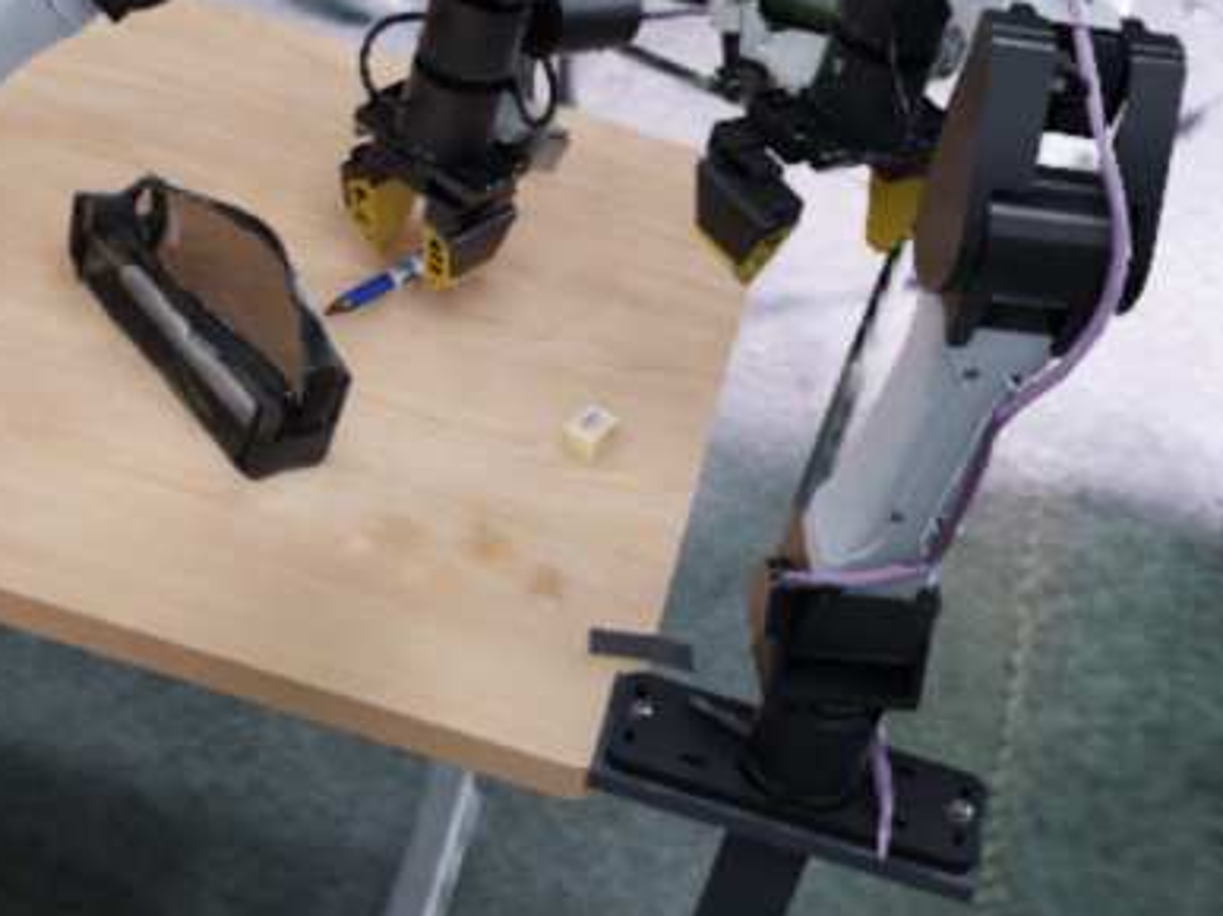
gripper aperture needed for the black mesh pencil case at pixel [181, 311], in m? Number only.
0.10

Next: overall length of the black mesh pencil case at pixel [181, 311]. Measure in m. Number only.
0.19

